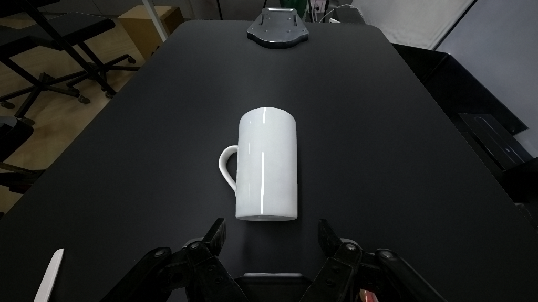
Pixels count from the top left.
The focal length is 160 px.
Q1. In the photo, does the white spoon appear to the left of the hand?
A1. Yes

Q2. In the photo, does the white mug @ (258, 130) appear to the left of the hand?
A2. Yes

Q3. In the photo, does pixel (189, 137) appear to the left of the hand?
A3. Yes

Q4. In the photo, does pixel (414, 183) appear to the left of the hand?
A4. No

Q5. In the photo, does pixel (0, 281) appear to the left of the hand?
A5. Yes

Q6. If the end effector travels 0.05 m straight along where it's pointed, does it stop short of the white mug @ (258, 130)?
A6. No

